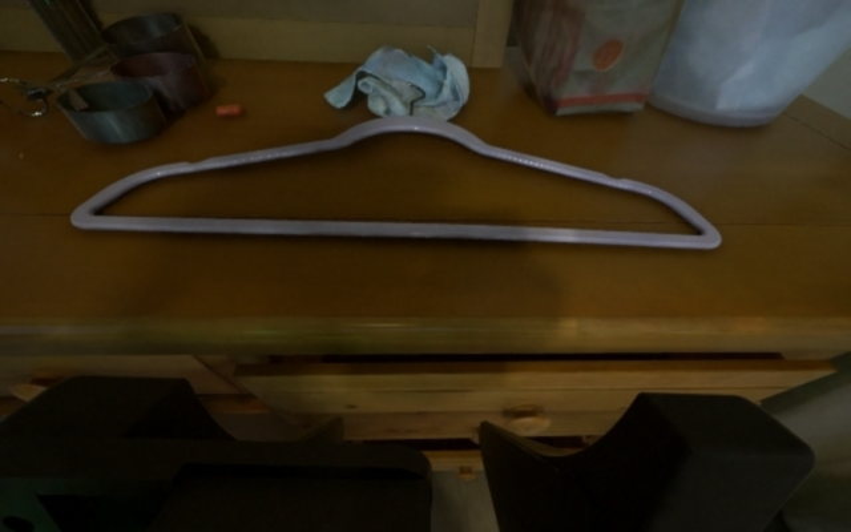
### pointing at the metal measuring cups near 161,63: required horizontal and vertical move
Left: 26.8 cm, then up: 20.1 cm

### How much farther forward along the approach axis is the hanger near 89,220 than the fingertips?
8.6 cm

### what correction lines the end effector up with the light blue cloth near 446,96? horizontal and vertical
Right: 3.1 cm, then up: 16.9 cm

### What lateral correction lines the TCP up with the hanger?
Left: 20.7 cm

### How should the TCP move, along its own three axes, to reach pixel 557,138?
Right: 13.8 cm, then up: 12.8 cm, then forward: 21.5 cm

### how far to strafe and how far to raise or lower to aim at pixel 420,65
Right: 0.4 cm, then up: 20.4 cm

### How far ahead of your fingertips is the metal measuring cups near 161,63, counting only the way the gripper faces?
27.4 cm

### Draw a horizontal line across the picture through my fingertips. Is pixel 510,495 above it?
No

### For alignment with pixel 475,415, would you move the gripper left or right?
Right

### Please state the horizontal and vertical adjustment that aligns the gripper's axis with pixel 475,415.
Right: 6.2 cm, then down: 15.0 cm

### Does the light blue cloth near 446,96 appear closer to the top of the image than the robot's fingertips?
Yes

